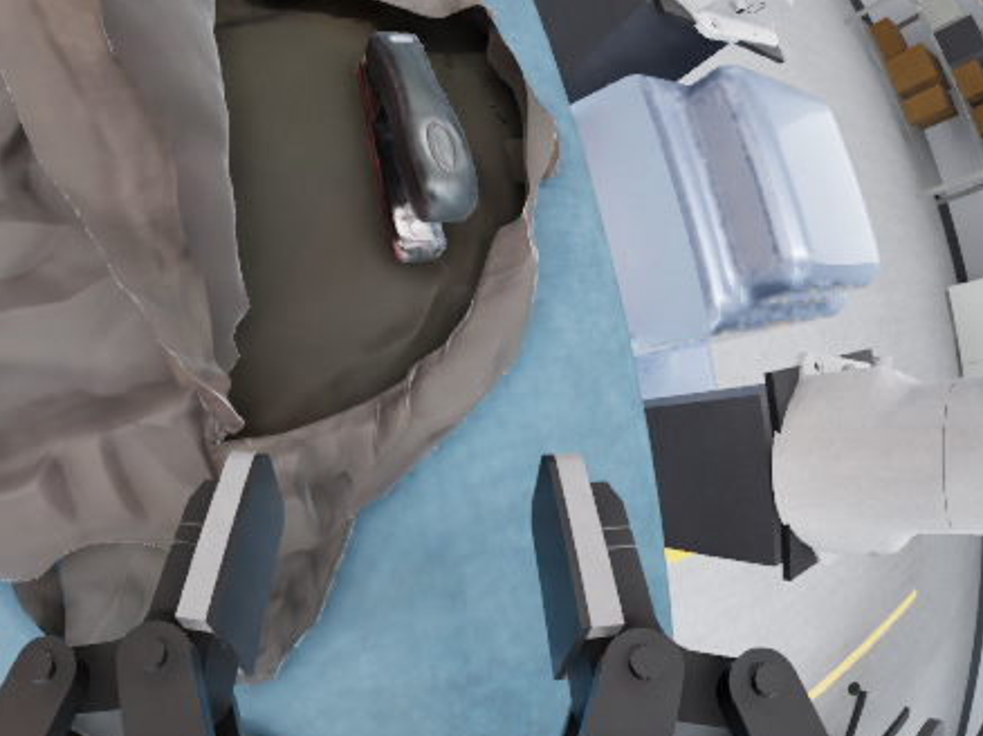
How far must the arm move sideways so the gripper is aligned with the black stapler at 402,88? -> Left by 0.8 cm
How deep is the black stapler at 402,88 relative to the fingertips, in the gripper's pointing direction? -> Approximately 19.5 cm
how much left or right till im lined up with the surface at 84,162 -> Left by 8.0 cm
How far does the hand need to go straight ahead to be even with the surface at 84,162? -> Approximately 5.2 cm
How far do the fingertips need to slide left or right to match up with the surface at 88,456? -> Left by 13.3 cm
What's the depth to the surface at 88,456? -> Approximately 19.5 cm
